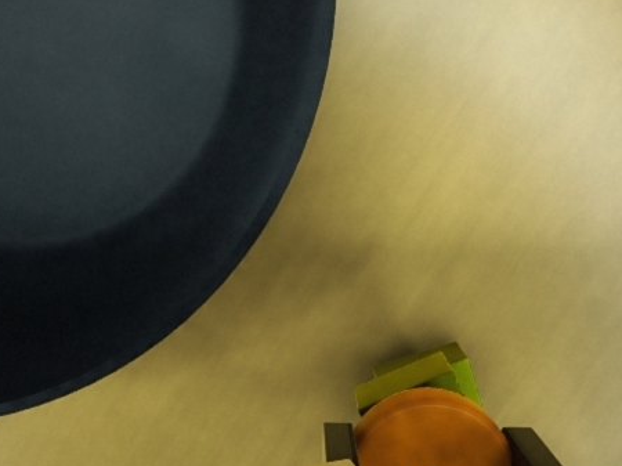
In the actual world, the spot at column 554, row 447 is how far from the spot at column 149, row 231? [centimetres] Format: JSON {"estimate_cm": 13.6}
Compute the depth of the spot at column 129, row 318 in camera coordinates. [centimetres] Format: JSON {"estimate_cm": 15.2}
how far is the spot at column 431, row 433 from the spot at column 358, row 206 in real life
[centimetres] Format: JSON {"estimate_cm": 7.0}
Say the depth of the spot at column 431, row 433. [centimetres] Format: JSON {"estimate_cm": 15.2}
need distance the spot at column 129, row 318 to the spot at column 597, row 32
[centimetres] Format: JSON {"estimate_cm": 14.6}
